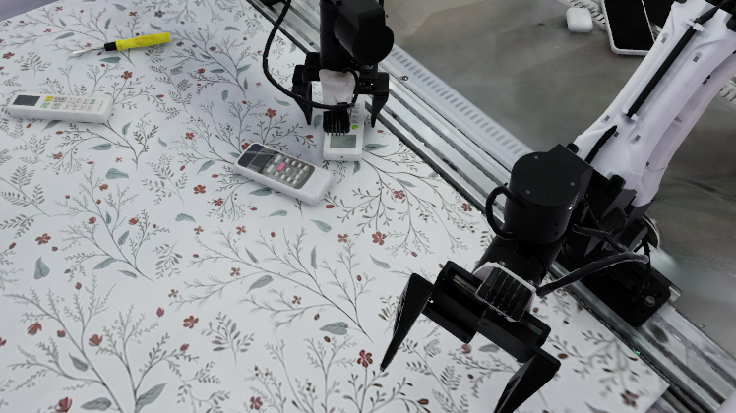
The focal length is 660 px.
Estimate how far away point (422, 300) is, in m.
0.548
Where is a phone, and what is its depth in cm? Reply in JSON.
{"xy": [625, 30], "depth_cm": 114.1}
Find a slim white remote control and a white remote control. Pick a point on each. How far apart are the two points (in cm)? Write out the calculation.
Slim white remote control: at (56, 111), depth ≈ 97.4 cm
White remote control: at (272, 161), depth ≈ 92.1 cm
Offset in the image plane ≈ 33.3 cm
Depth offset = 97.4 − 92.1 = 5.3 cm
Total distance = √(offset in the image plane² + depth offset²) = √(33.3² + 5.3²) = 33.7 cm
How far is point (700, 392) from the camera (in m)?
0.730
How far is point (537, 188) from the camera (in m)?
0.547
